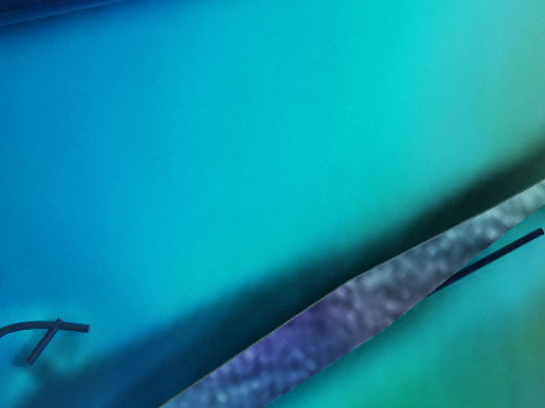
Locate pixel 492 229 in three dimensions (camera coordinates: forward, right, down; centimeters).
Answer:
(14.4, 3.5, 0.4)

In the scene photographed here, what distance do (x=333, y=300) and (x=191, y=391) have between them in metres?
0.027

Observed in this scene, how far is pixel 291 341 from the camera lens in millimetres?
143

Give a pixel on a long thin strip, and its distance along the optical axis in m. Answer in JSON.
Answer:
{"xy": [277, 350], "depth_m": 0.143}

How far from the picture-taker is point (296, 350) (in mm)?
143

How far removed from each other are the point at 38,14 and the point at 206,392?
7.1cm

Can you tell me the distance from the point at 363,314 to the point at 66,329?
1.96 inches

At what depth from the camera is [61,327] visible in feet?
0.491

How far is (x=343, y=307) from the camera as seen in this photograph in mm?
143

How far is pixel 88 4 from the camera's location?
0.155 m

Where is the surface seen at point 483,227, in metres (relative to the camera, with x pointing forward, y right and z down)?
(0.144, 0.033, 0.004)

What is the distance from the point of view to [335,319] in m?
0.143

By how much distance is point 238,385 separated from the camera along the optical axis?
143mm

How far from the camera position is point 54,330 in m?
0.150
